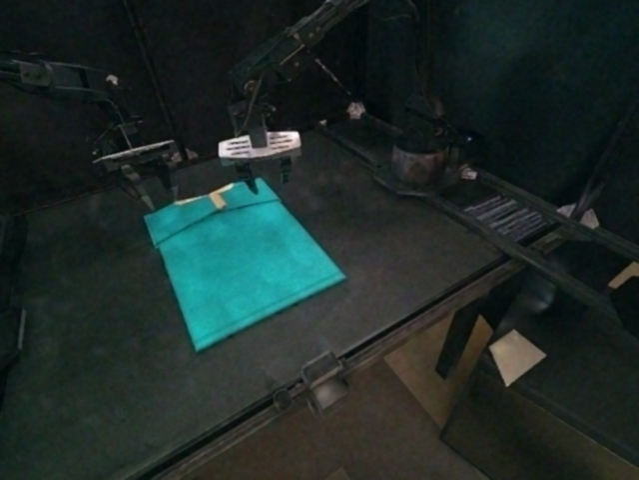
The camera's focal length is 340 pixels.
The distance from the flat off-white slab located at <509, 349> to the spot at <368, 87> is 33.7 inches.
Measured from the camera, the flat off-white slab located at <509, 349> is 29.7 inches away.
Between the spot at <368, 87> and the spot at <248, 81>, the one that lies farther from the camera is the spot at <368, 87>.
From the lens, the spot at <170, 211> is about 30.6 inches away.
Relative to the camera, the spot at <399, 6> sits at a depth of 33.7 inches.
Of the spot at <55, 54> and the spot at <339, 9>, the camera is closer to the spot at <339, 9>.
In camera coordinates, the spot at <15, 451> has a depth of 16.5 inches.
